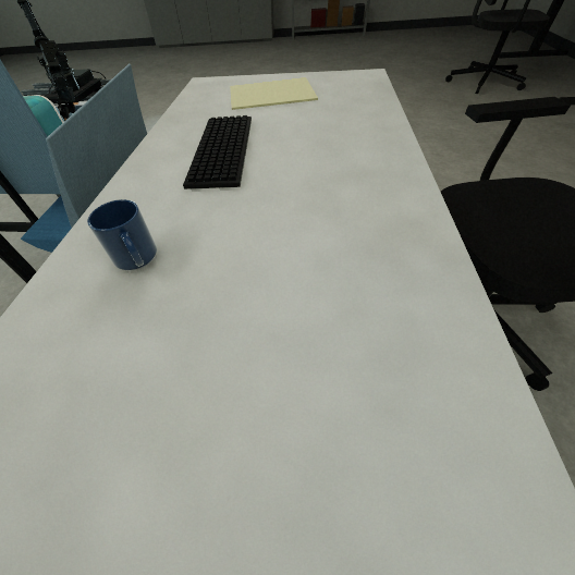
- So how much further back is the computer keyboard at (x=225, y=166) than the desk mug at (x=122, y=231), then?
(1) 39.1 cm
(2) 24.4 cm
- (2) 24.4 cm
- is the camera less than 20 cm away from point (x=431, y=267)
(1) No
(2) Yes
- (1) No
- Seen from the camera, which is farther off, point (x=279, y=155) or point (x=32, y=362)?
(1) point (x=32, y=362)
(2) point (x=279, y=155)
- (2) point (x=279, y=155)
- What's the range from the camera to point (x=528, y=417)?
(1) 20.2 cm
(2) 36.4 cm
- (2) 36.4 cm
